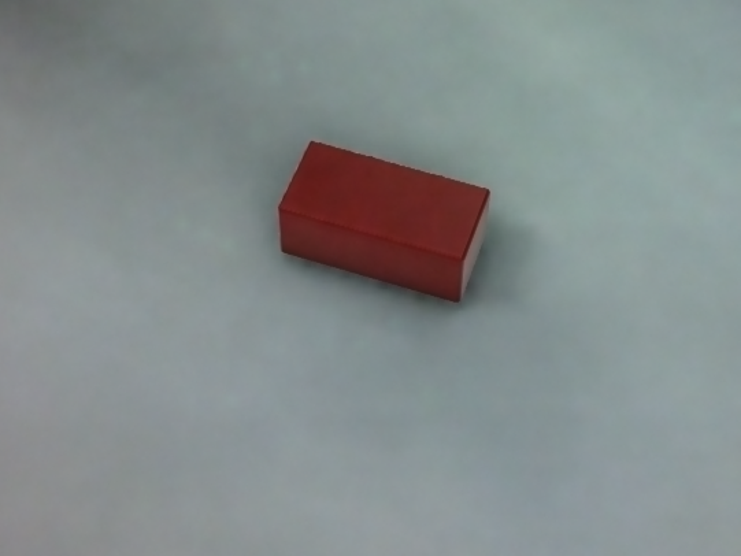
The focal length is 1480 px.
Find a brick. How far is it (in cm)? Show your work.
Location: (407, 210)
Edge pixels: (284, 192), (480, 248)
Apparent size = √((480 − 284)² + (248 − 192)²) = 204 px
True size ≈ 4.2 cm
Distance = focal length × true size / apparent size = 1480 × 4.2 / 204 = 30.5 cm
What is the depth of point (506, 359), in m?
0.299
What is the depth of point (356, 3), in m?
0.359
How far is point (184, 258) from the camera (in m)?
0.311
